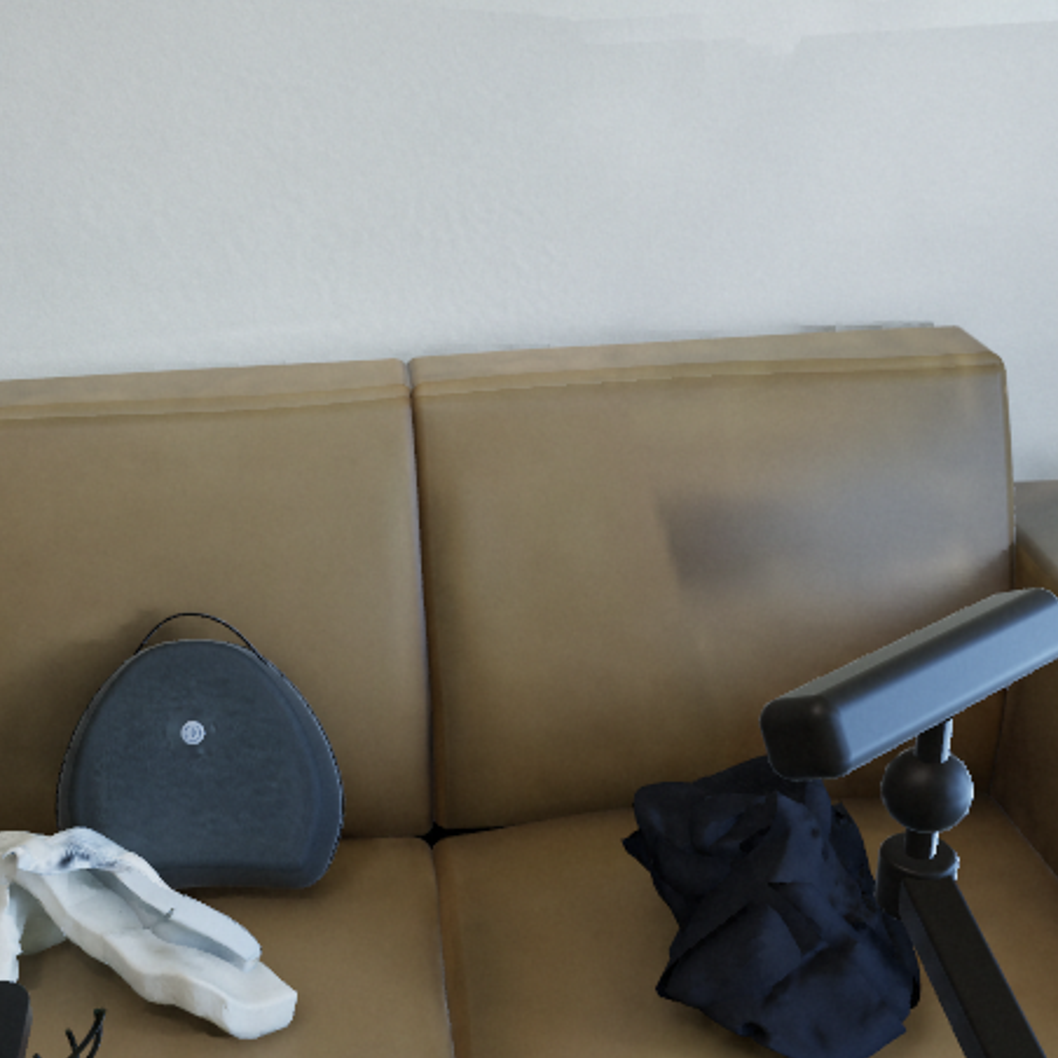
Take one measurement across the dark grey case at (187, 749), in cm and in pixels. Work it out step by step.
Real span ≈ 26.3 cm
Endpoints: (91, 701), (341, 826)
Span in pixels = √((341 - 91)² + (826 - 701)²) = 280 px
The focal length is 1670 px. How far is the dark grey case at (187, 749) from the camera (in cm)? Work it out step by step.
Distance = focal length · real span / span in pixels = 1670 · 26.3 / 280 = 156.9 cm
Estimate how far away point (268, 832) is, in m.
1.54
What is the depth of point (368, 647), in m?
1.64
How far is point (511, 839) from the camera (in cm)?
168.6
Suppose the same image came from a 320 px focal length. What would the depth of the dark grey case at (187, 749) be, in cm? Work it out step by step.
Distance = focal length · real span / span in pixels = 320 · 26.3 / 280 = 30.1 cm
